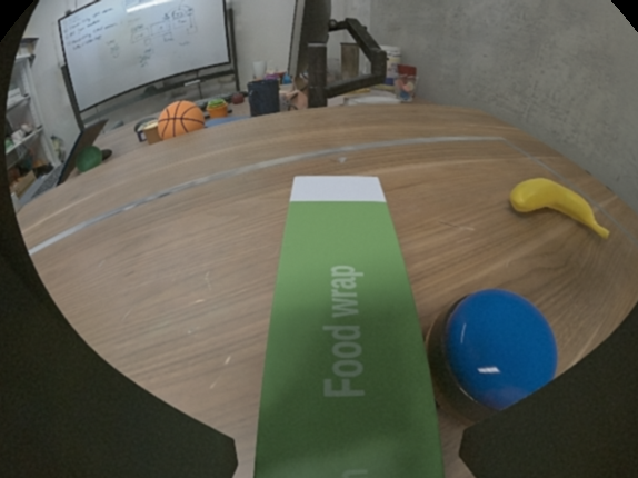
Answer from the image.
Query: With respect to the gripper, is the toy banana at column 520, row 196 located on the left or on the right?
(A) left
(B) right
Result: (B)
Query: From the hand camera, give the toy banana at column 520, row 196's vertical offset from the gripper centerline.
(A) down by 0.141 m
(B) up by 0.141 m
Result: (B)
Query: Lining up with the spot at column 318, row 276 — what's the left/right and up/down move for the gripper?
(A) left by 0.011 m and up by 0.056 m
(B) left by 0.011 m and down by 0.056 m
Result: (A)
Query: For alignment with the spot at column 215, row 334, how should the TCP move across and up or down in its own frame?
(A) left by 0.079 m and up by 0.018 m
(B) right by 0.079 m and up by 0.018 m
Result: (A)
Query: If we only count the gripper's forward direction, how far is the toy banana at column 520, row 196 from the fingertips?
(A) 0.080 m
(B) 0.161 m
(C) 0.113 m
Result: (B)
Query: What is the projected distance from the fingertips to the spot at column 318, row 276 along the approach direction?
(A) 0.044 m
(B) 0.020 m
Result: (A)
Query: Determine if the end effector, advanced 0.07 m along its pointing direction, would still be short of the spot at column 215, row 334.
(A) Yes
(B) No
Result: (A)
